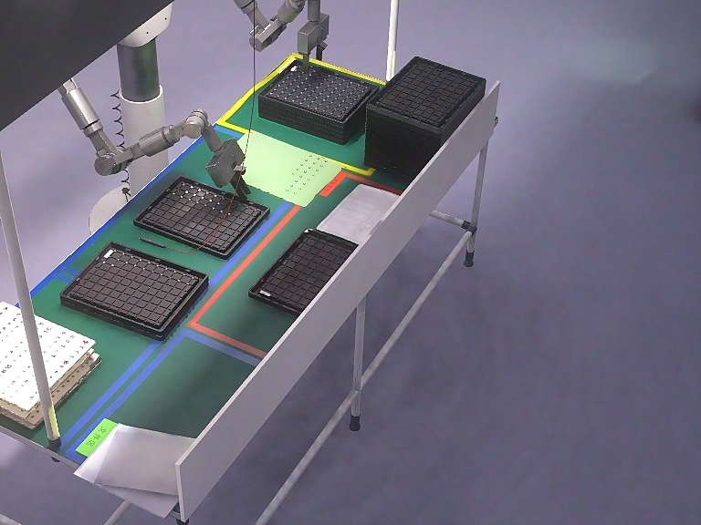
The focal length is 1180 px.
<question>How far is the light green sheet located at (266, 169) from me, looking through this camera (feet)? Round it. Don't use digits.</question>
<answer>Fourteen feet.</answer>
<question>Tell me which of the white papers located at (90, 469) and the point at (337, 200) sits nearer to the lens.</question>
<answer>The white papers located at (90, 469).</answer>
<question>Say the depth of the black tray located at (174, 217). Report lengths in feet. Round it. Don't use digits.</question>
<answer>Thirteen feet.</answer>
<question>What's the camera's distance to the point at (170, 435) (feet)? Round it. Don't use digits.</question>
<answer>Eleven feet.</answer>
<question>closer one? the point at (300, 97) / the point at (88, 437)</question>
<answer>The point at (88, 437).</answer>
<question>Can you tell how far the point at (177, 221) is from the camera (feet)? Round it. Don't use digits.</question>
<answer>Thirteen feet.</answer>
